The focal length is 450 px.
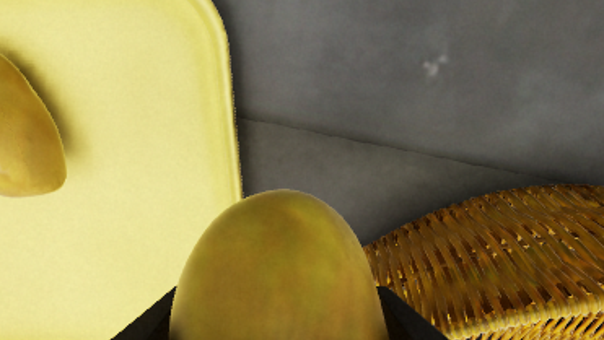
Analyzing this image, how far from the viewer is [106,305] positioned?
253 millimetres

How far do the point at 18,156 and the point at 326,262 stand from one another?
142 mm

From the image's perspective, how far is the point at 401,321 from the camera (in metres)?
0.09

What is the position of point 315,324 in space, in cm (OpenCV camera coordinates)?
(0.2, 2.6, 7.2)

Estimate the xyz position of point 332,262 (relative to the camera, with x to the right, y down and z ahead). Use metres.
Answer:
(0.005, 0.017, 0.080)

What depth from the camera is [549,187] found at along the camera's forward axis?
8.41 inches

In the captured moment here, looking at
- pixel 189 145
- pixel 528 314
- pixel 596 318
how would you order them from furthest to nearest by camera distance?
1. pixel 596 318
2. pixel 189 145
3. pixel 528 314

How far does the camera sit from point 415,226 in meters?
0.23

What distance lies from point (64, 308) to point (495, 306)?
23.8cm

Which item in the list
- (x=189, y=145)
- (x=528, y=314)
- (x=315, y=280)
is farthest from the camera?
(x=189, y=145)

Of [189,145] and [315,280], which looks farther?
[189,145]

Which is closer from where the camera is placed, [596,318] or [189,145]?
[189,145]

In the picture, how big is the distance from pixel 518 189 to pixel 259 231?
0.568 feet

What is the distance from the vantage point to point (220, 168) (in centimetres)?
21.2

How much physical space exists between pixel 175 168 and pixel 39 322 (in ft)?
0.49

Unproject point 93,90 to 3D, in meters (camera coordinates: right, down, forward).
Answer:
(-0.094, -0.035, 0.198)

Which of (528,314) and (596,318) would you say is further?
(596,318)

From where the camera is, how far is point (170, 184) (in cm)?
21.8

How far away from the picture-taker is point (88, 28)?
0.19m

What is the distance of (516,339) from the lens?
0.841ft

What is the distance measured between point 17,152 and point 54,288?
0.12 meters

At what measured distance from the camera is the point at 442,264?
186 mm

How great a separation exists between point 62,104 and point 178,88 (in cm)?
5.6
